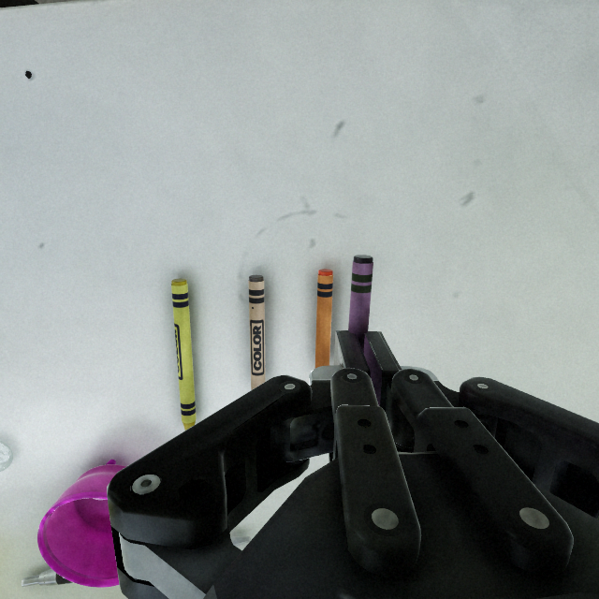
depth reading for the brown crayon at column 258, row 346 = 22cm
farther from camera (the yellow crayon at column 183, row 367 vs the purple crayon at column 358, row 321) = the yellow crayon
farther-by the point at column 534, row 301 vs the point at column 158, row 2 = 5cm
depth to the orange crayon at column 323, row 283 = 21cm
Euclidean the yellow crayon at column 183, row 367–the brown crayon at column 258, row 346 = 4cm
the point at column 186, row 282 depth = 21cm
